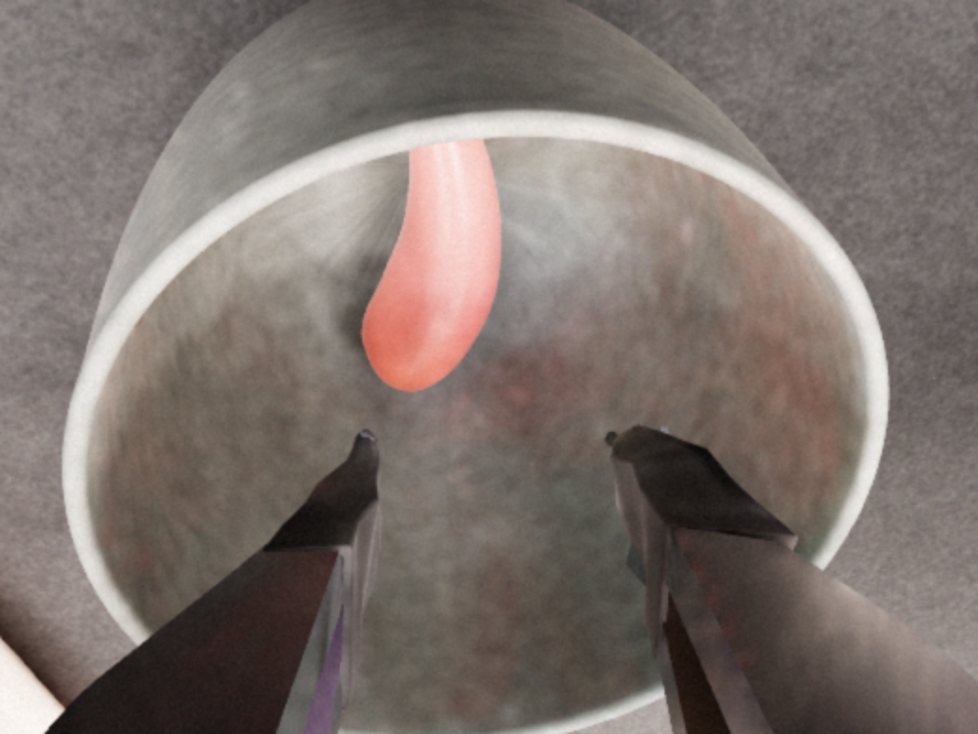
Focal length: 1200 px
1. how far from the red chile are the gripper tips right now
55 millimetres
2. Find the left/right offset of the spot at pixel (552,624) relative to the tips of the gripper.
9 millimetres to the right
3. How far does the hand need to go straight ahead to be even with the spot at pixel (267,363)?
55 millimetres
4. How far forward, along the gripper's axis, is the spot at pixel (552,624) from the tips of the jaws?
9 millimetres
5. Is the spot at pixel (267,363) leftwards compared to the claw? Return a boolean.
true
